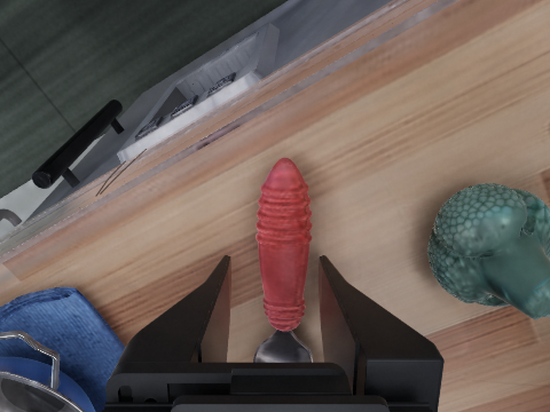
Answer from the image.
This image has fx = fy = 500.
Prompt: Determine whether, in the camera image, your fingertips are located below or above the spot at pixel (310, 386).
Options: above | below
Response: above

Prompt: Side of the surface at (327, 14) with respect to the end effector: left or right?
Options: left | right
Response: right

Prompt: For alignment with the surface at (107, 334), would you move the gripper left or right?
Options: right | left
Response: left

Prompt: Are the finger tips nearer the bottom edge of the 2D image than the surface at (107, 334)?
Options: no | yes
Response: no

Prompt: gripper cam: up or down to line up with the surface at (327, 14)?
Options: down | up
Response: up

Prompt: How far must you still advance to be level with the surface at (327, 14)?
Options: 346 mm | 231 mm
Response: 231 mm

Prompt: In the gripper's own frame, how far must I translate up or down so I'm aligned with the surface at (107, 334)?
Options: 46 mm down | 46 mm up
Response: 46 mm down

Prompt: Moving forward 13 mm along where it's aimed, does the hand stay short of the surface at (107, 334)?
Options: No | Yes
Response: Yes

